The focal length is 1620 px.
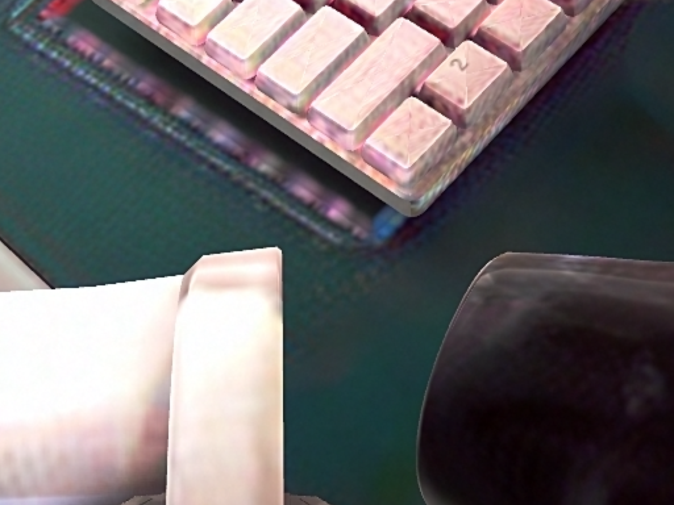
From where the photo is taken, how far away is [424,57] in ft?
1.407

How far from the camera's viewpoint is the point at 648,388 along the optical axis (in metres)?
0.285

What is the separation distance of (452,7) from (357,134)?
0.047 m

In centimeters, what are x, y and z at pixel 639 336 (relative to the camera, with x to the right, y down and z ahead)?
(5.3, 1.5, 29.1)

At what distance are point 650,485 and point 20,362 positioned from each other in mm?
129

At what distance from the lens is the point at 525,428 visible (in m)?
0.292

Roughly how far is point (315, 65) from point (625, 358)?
167 millimetres

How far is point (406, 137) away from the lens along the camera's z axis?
16.40 inches

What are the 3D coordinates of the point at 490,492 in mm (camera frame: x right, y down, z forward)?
(28, 44, 299)

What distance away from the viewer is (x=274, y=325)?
6.54 inches

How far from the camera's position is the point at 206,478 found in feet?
0.509

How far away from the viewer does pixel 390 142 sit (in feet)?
1.365

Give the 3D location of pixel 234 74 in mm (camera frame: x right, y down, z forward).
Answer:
(-28, -49, 438)

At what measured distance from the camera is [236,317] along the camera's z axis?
168mm

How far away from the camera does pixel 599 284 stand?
0.302 m
